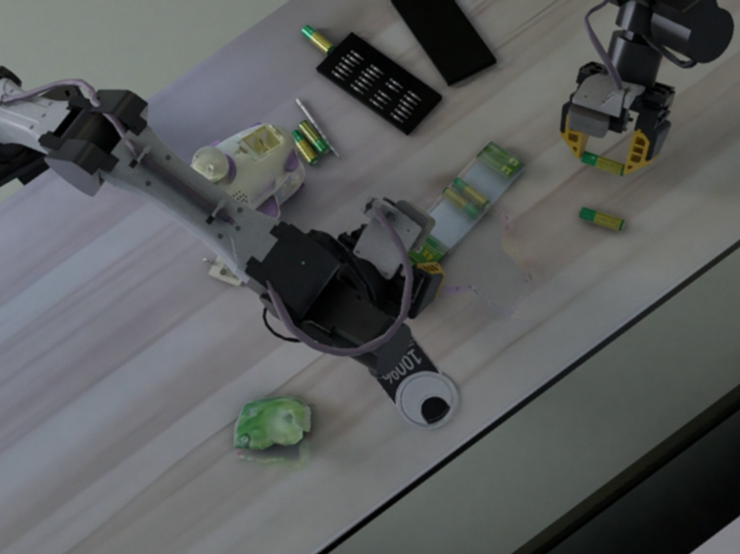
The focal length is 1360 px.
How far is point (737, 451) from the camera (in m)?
2.09
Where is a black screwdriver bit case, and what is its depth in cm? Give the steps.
Pixel: (382, 89)
Edge pixels: (363, 105), (394, 61)
Size in pixels = √((394 − 363)² + (105 − 61)²) = 54 px
Actual size ≈ 6.7 cm
Distance = focal length × actual size / size in pixels = 1360 × 6.7 / 54 = 168.7 cm
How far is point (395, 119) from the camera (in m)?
1.59
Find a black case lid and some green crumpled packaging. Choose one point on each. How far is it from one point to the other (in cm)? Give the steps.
Black case lid: pixel (465, 54), depth ≈ 160.4 cm
Green crumpled packaging: pixel (277, 414), depth ≈ 146.1 cm
Gap across the image ≈ 46.6 cm
Depth gap = 160.4 − 146.1 = 14.3 cm
Straight-line distance = √(gap across the image² + depth gap²) = √(46.6² + 14.3²) = 48.7 cm
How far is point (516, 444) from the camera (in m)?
2.17
